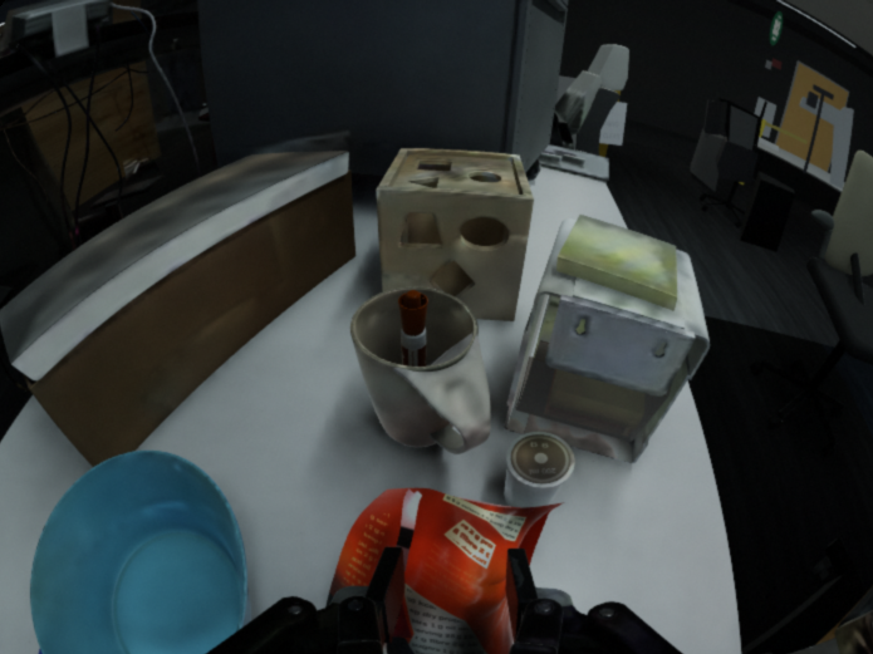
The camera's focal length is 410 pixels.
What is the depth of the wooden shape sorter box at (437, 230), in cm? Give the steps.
Real span ~ 13.9 cm
Edge pixels: (378, 225), (527, 239)
Span in pixels = sqrt((527 - 378)**2 + (239 - 225)**2) = 150 px
Distance from the camera = focal length * real span / span in pixels = 410 * 13.9 / 150 = 38.0 cm
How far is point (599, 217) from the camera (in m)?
0.670
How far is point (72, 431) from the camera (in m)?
0.204
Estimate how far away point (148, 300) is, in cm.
25.2
